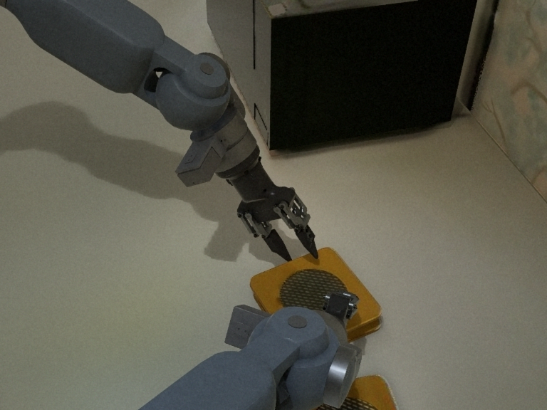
The spot at pixel [268, 309] — depth?
[a] 81.1 inches [b] 40.3 inches [c] 163.2 inches
Answer: [b] 40.3 inches
The spot at pixel [285, 1] — depth?
[a] 93.8 inches [b] 45.9 inches
Answer: [b] 45.9 inches
The spot at pixel [340, 65] — depth?
[a] 48.0 inches [b] 71.5 inches
Answer: [a] 48.0 inches
The spot at pixel [224, 46] — depth?
[a] 103.3 inches [b] 59.1 inches
Answer: [b] 59.1 inches
The spot at pixel [373, 26] — depth?
[a] 46.7 inches [b] 100.1 inches
Answer: [a] 46.7 inches
The spot at pixel [197, 181] — depth?
[a] 36.3 inches [b] 54.1 inches
Answer: [a] 36.3 inches
